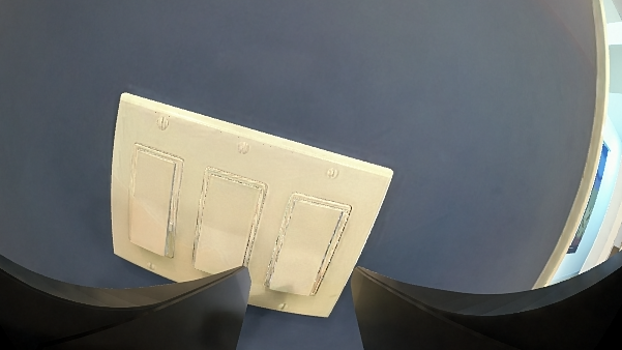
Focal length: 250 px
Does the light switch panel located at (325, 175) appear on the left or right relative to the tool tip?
right
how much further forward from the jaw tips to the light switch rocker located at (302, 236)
3.3 cm
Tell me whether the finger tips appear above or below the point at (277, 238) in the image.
below
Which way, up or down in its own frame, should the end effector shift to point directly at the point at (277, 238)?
down
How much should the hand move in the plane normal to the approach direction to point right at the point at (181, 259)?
7.4 cm to the left; 2.8 cm down
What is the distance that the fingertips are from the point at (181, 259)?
8.3 cm
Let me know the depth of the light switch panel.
12.3 cm
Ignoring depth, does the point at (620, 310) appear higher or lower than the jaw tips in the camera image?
lower
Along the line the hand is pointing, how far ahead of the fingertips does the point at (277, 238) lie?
3.4 cm
